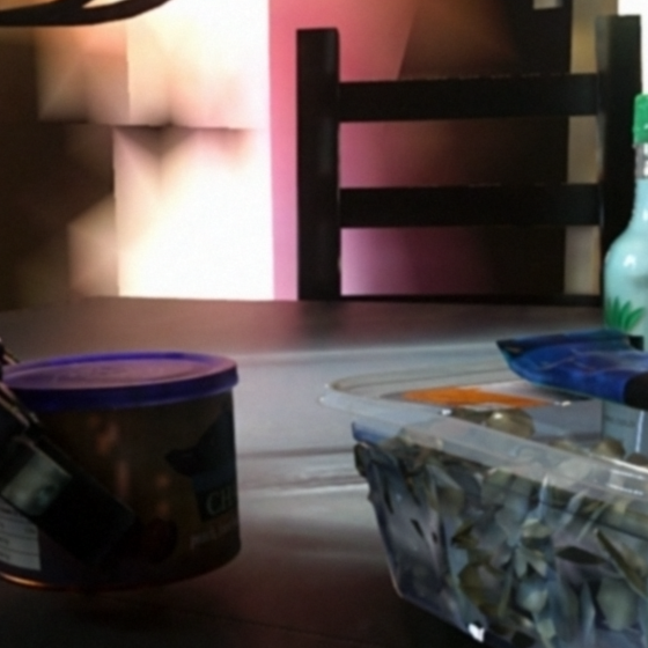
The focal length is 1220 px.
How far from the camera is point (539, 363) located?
1.281ft

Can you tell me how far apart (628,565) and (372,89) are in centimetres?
125.6

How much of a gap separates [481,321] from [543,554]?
825mm

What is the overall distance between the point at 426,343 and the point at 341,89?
585mm

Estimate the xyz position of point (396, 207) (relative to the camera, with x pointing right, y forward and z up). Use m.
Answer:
(0.086, 1.483, 0.139)

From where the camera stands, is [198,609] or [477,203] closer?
[198,609]

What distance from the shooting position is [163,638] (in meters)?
0.36

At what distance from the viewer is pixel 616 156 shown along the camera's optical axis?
143.3cm

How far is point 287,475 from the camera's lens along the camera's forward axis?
56.5 cm

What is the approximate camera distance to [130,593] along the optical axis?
40.5cm

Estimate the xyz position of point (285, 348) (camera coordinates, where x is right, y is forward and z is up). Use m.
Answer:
(-0.031, 0.984, -0.020)

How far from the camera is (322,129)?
148.4cm

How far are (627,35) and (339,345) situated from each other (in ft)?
2.16

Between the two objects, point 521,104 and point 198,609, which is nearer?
point 198,609

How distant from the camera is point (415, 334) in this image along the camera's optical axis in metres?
1.05

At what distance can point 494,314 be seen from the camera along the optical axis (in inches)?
46.87
